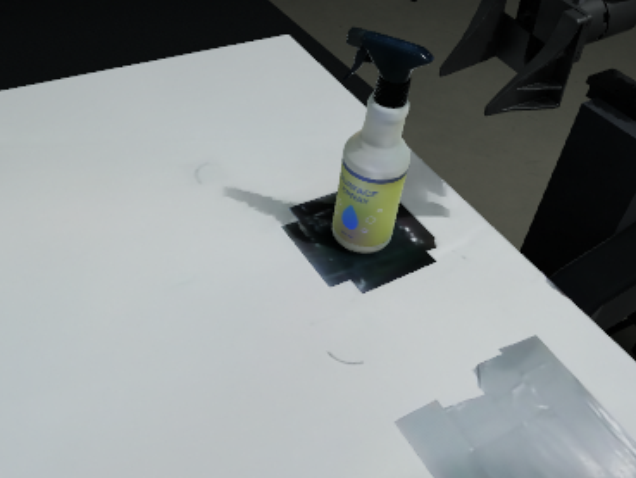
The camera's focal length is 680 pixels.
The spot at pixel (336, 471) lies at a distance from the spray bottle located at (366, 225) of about 0.259 m.
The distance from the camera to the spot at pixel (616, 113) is 1.039 m.
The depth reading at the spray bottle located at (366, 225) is 0.732 m.
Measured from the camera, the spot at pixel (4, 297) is 0.677 m away.
